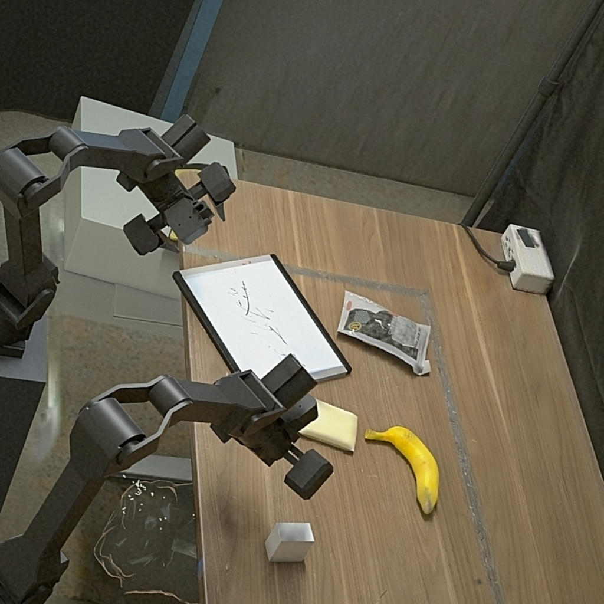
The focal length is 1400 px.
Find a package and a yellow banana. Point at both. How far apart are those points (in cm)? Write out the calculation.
Package: at (390, 331), depth ~ 241.5 cm
Yellow banana: at (402, 442), depth ~ 227.6 cm
Offset across the image ~ 17.7 cm
Depth offset = 241.5 - 227.6 = 13.9 cm
Straight-line distance = sqrt(offset across the image**2 + depth offset**2) = sqrt(17.7**2 + 13.9**2) = 22.5 cm
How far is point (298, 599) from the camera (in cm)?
202.8
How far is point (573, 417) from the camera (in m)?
2.50
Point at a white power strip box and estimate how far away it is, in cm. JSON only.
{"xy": [521, 262], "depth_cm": 267.5}
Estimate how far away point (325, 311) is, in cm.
246.1
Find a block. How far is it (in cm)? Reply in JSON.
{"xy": [287, 541], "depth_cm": 202.2}
